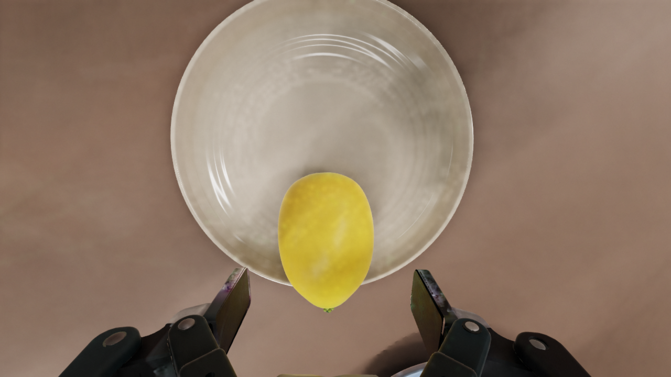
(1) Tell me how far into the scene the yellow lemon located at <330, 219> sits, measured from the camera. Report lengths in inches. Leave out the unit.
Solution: 5.8
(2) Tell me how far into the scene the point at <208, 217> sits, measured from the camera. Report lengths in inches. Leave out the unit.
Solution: 7.6
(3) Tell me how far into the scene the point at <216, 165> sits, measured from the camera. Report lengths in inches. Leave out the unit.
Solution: 7.7
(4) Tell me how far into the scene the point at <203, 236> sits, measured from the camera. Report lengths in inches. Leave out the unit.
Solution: 8.6
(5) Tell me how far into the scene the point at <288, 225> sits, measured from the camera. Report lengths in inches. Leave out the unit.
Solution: 6.1
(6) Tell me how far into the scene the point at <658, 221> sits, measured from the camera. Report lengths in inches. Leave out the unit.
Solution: 8.6
